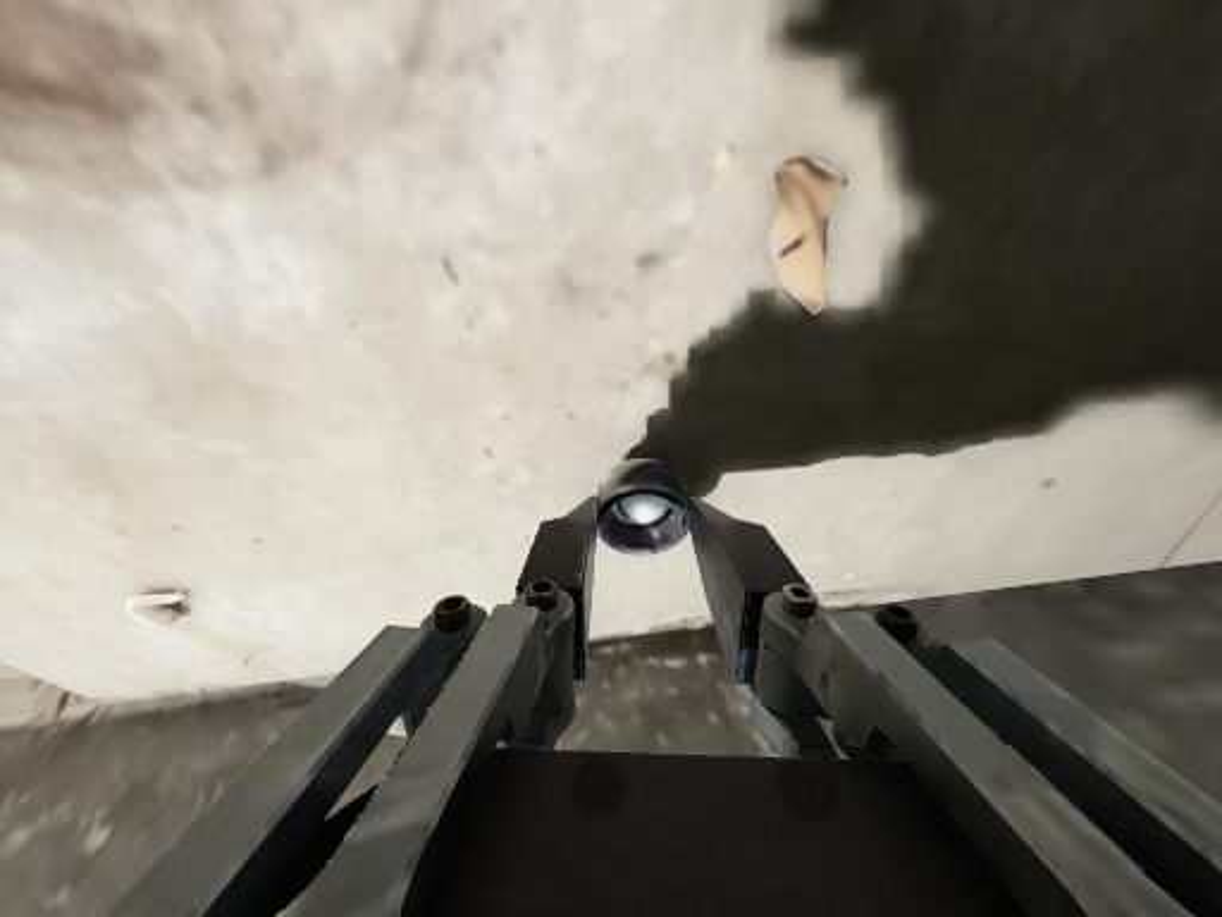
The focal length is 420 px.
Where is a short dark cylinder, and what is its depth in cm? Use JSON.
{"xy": [662, 512], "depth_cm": 14.3}
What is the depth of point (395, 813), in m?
0.032
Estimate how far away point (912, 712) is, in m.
0.041
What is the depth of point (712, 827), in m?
0.036
